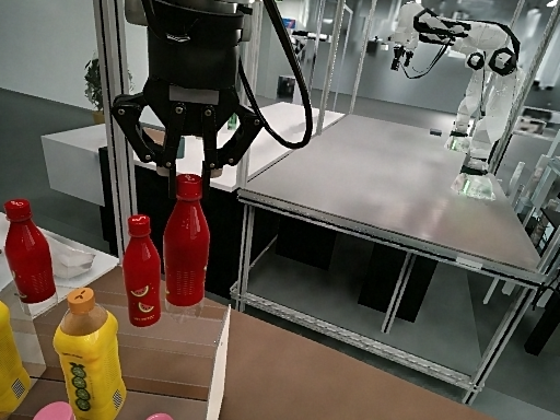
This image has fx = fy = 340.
Jaw opening for the red bottle located at (186, 188)?
I'd say 1.0 inches.
From the yellow bottle located at (93, 334), how far is the red bottle located at (186, 188)?
My estimate is 8.8 inches.
